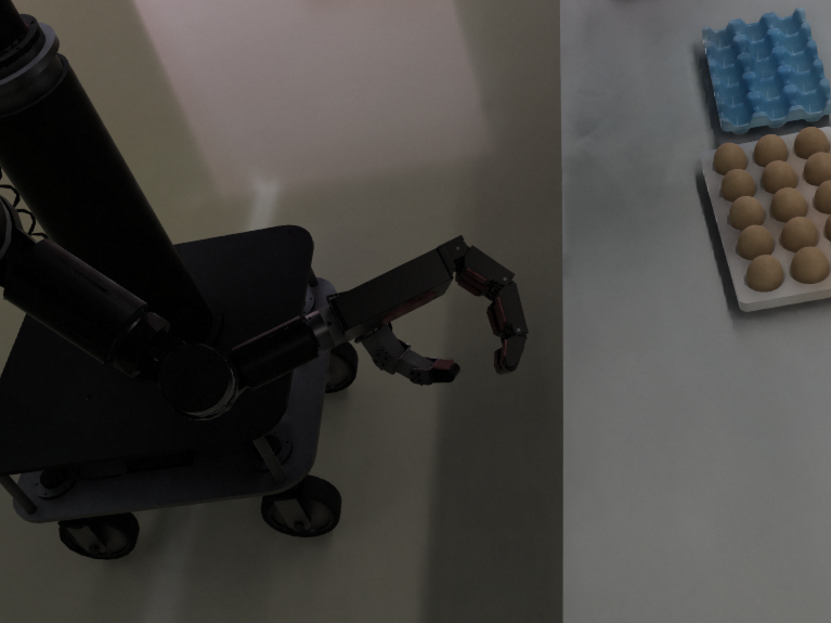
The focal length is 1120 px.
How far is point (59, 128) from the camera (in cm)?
165.8
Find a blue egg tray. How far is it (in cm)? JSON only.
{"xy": [741, 57], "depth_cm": 158.4}
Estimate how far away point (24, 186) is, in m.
1.716
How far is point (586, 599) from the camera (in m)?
1.107
